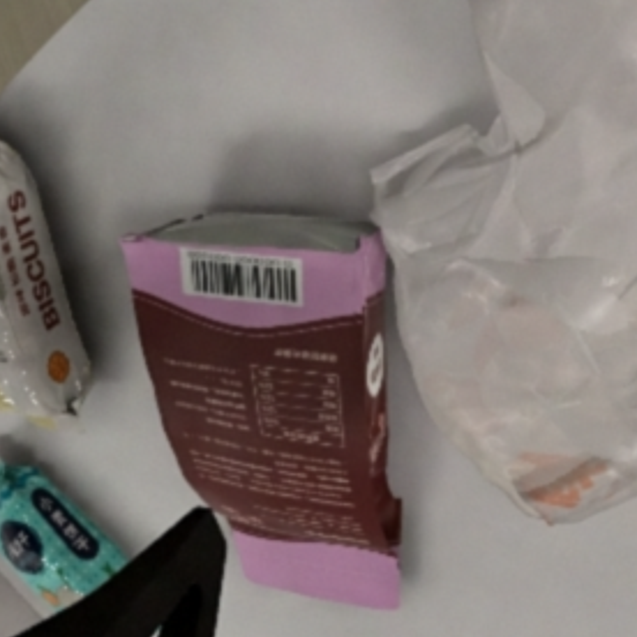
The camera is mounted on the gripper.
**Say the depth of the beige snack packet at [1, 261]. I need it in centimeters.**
24.3

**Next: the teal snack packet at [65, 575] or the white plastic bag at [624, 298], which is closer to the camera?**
white plastic bag

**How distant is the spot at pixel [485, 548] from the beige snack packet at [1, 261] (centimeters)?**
27.0

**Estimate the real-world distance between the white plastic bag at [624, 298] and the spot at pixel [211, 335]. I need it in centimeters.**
14.1

